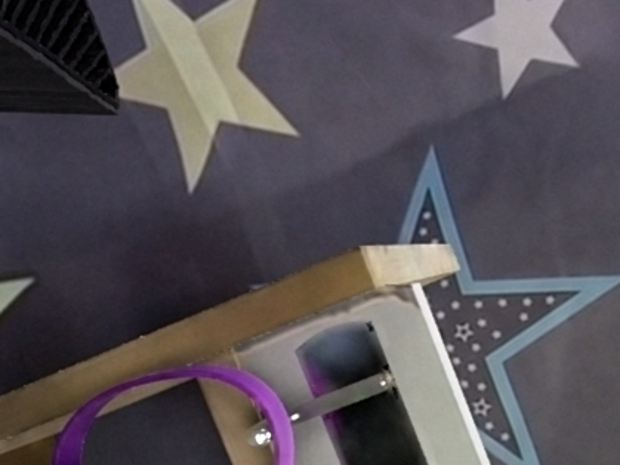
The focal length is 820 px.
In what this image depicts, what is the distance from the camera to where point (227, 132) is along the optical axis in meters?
0.488

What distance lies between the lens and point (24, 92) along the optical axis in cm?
17.8

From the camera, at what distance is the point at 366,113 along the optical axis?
470mm

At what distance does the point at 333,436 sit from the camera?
0.834ft

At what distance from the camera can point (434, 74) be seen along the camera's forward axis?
0.459 meters

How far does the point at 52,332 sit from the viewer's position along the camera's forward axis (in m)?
0.520

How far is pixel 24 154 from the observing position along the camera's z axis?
1.710 feet

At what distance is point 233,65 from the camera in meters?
0.481

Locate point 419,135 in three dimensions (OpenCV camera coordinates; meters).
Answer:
(0.062, -0.053, 0.464)

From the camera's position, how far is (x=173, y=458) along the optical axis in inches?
19.57
